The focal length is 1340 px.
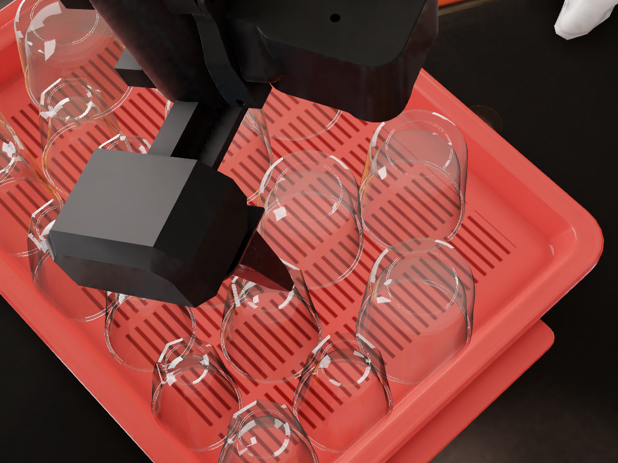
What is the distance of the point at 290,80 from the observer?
16.69 inches

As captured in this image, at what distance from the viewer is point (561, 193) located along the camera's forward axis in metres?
0.66

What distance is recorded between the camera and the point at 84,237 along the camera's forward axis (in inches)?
16.93

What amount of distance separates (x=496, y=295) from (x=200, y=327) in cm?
14.7

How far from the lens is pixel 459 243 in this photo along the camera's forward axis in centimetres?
67.4

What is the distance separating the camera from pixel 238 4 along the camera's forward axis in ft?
1.36

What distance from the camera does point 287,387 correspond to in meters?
0.64

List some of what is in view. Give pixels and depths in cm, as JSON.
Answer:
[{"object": "clear small glass cup", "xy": [418, 275], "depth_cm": 60.4}]

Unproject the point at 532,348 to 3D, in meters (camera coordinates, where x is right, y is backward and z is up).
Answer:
(0.106, -0.634, -0.055)

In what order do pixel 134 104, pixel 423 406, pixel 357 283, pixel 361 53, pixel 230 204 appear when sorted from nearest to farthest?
pixel 361 53 < pixel 230 204 < pixel 423 406 < pixel 357 283 < pixel 134 104

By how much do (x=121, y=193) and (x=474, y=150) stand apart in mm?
290

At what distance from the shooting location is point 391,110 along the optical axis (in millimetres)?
422

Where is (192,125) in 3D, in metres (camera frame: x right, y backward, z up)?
(-0.039, -0.450, 0.036)

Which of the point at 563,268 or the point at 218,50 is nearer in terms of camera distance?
the point at 218,50

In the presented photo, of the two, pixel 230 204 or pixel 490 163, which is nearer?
pixel 230 204

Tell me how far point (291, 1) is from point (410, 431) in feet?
0.85

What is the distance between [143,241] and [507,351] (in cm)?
26.6

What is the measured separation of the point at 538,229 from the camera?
675mm
